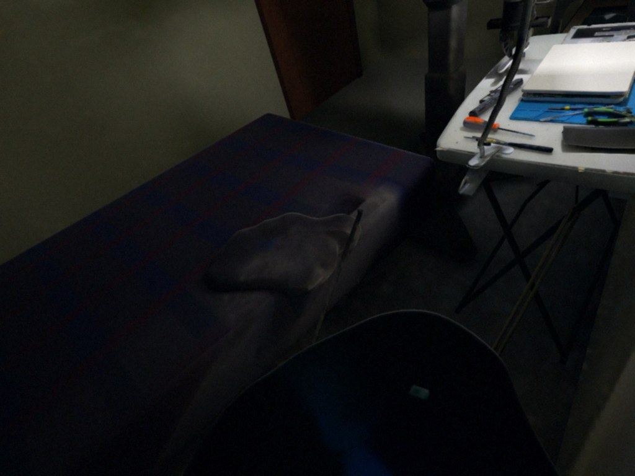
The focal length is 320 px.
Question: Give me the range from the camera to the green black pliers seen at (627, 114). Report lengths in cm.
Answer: approx. 65.8 cm

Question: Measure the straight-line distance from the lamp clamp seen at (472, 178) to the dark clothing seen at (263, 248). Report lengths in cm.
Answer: approx. 56.3 cm

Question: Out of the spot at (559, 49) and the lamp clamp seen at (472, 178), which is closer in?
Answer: the lamp clamp seen at (472, 178)

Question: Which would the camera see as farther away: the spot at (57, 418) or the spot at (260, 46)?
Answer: the spot at (260, 46)

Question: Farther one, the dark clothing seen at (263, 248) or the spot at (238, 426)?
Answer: the dark clothing seen at (263, 248)

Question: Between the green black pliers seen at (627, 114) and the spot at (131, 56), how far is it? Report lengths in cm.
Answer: approx. 218.5 cm

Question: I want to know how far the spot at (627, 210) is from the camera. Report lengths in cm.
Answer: approx. 127.8 cm

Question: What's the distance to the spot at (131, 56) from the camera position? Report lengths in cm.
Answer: approx. 181.7 cm

